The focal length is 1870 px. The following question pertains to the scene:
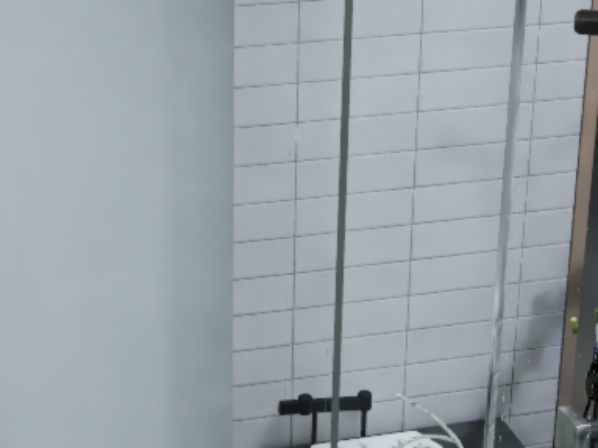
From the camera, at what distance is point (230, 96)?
131.91 inches

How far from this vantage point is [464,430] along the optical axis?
3.67 m

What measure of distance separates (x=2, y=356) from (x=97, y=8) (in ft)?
2.21

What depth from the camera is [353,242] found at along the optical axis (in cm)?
347.2

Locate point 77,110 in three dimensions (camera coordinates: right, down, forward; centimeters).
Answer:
(-38.7, -19.9, 327.6)

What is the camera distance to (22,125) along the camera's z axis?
10.690 feet

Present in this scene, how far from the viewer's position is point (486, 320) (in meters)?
3.63

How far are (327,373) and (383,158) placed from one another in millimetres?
444

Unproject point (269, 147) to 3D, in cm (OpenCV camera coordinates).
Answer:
(-5.3, -13.7, 334.5)

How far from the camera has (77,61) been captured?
3242 millimetres

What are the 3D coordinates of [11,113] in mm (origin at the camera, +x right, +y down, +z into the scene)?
(-497, -191, 3244)

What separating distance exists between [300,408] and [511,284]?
476mm

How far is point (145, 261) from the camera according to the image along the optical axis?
3430 millimetres

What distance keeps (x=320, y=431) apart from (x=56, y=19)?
971 mm

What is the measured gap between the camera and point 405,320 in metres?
3.57

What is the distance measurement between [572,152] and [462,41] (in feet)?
1.10

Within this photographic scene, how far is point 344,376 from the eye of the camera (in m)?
3.58
